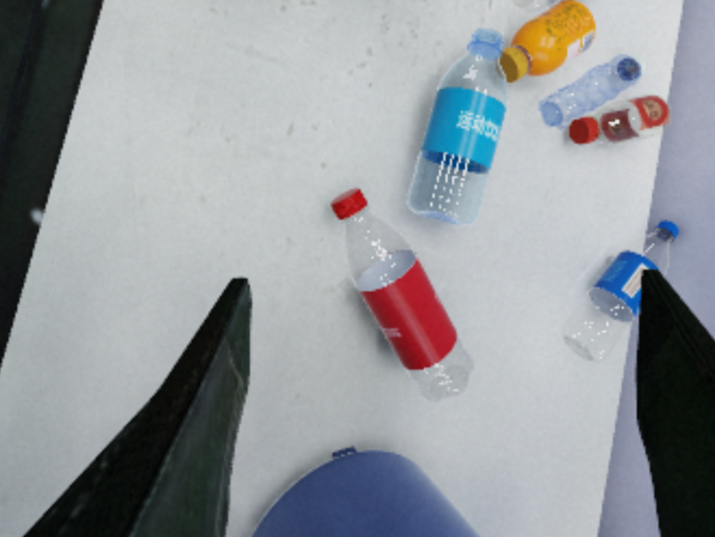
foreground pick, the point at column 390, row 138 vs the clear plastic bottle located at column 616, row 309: the point at column 390, row 138
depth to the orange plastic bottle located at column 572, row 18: 389 millimetres
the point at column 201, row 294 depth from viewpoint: 397 millimetres
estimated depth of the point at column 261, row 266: 408 millimetres
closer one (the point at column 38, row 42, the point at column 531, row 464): the point at column 38, row 42
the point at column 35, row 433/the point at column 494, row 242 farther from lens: the point at column 494, row 242
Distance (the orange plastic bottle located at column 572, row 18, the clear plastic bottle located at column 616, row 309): 355 millimetres
